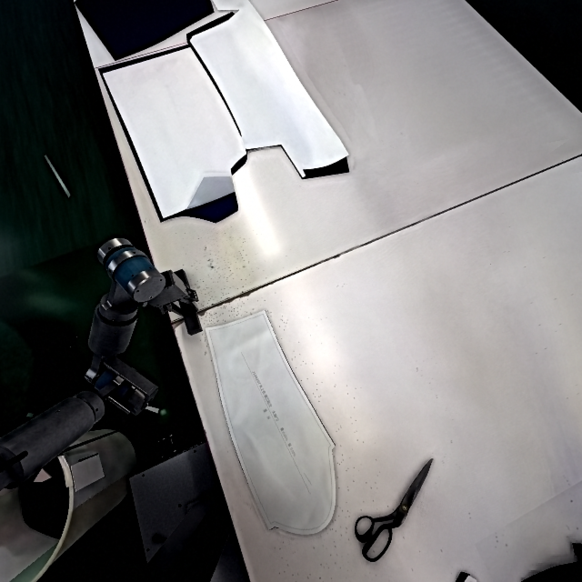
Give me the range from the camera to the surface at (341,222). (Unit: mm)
994 millimetres from the camera.
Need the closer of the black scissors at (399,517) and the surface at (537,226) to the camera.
Looks like the black scissors at (399,517).
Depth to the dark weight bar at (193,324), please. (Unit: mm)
Roughly 790 millimetres.
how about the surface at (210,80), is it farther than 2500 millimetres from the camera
No.
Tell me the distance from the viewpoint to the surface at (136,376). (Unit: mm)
Maybe 600 millimetres.
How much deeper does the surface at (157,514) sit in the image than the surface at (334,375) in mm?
313 millimetres.
